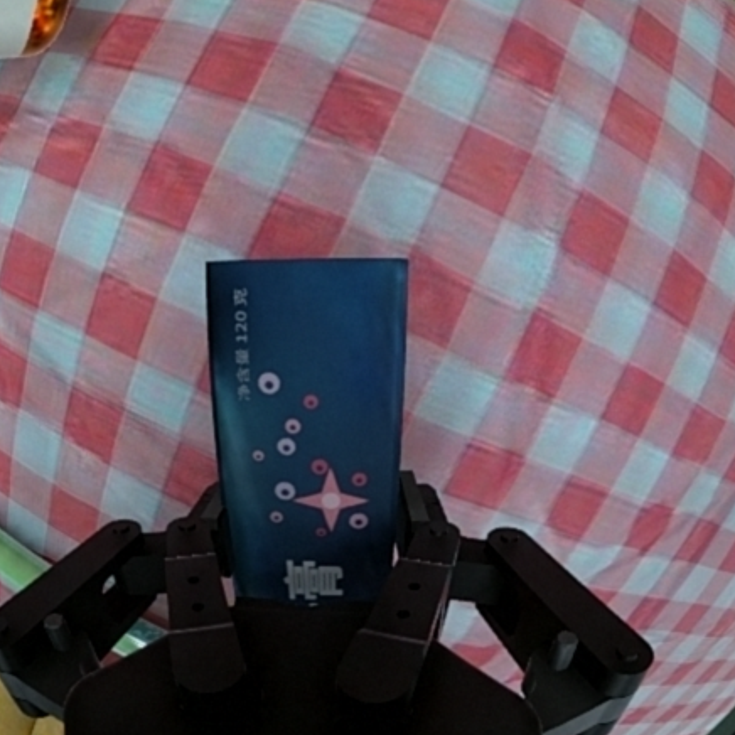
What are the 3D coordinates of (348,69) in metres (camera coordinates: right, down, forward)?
(-0.007, -0.126, 0.162)

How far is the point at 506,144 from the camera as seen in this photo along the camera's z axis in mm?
172

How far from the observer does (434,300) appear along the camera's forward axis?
186 millimetres

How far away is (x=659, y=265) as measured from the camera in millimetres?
188

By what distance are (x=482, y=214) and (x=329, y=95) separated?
0.272ft

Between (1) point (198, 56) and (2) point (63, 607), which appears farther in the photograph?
(1) point (198, 56)

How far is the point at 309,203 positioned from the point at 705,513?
296mm

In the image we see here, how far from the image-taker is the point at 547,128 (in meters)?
0.17

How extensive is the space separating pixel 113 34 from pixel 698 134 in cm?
30.5

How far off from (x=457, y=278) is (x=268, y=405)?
0.339ft

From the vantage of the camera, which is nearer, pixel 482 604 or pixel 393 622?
pixel 393 622

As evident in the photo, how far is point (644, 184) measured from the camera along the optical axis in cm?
17.9

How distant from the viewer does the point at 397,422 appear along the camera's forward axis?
4.78 inches

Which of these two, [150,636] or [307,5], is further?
[150,636]

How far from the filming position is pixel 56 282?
0.17 m

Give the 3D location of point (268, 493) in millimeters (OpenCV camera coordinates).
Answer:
(-28, 36, 124)

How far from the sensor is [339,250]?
0.589ft

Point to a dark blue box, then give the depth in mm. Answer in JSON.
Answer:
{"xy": [307, 324], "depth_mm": 114}
